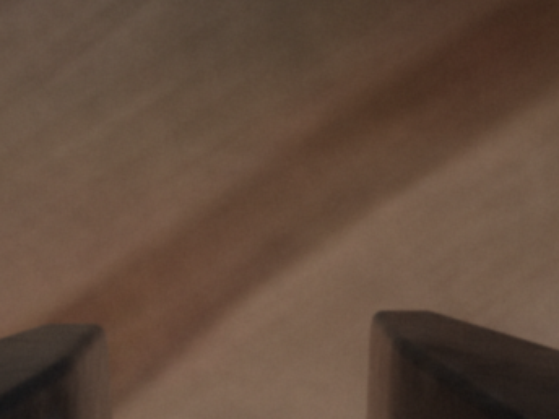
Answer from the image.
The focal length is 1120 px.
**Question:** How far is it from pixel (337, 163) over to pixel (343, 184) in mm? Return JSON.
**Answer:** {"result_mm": 3}

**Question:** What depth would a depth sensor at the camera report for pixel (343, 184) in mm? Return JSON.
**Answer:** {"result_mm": 135}

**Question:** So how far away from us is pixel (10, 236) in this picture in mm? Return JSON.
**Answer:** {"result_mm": 137}

